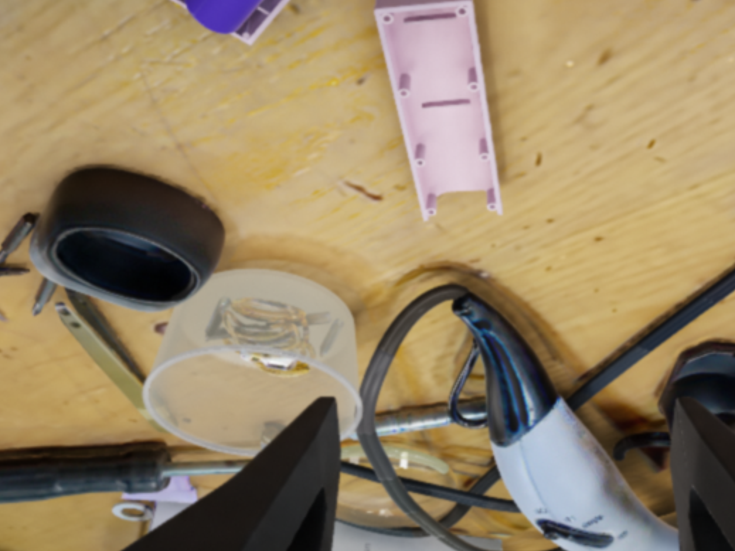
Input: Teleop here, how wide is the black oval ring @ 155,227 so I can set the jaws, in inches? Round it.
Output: 2 in
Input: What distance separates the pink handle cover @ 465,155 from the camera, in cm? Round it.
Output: 27 cm
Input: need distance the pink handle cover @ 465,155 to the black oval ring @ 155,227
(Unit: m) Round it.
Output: 0.09 m
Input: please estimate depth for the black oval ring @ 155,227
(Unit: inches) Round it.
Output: 11 in
